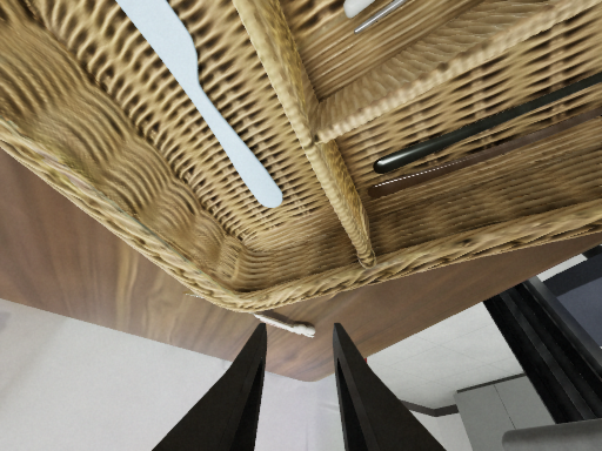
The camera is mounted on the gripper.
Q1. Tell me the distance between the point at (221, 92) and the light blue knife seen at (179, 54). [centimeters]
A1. ~2.6 centimetres

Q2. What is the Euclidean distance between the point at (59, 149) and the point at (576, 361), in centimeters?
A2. ~66.3 centimetres

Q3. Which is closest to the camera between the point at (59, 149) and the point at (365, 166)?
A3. the point at (59, 149)

